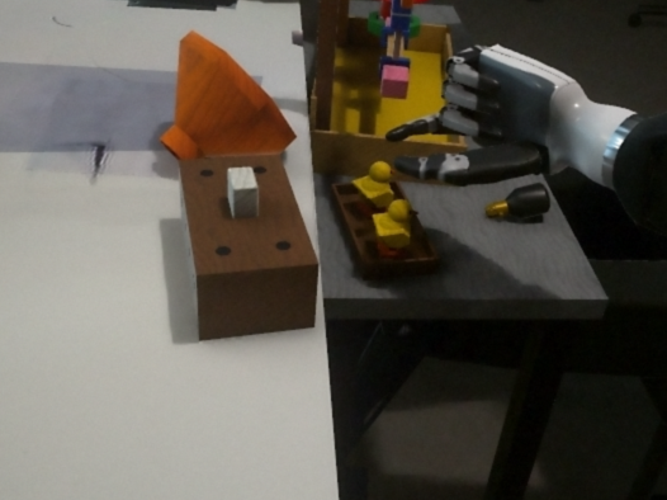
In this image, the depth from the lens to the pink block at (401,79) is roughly 0.707m.
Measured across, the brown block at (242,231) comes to 0.075m.
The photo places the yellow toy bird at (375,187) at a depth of 0.686m.
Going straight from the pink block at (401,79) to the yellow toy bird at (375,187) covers 0.103m.
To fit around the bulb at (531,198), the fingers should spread 0.029m.
